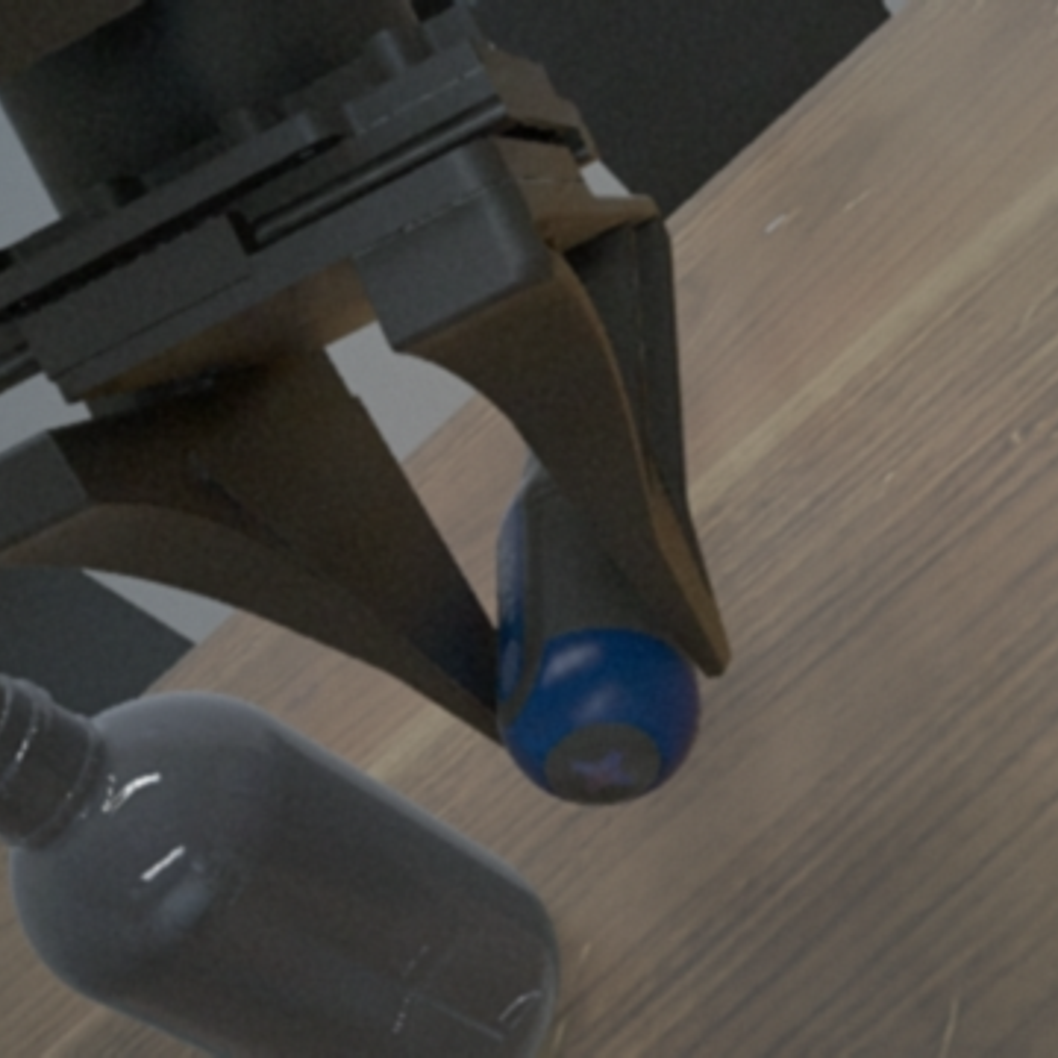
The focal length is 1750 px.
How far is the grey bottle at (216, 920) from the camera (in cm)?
32.3
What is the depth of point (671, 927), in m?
0.380
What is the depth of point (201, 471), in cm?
23.8
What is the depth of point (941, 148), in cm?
47.5
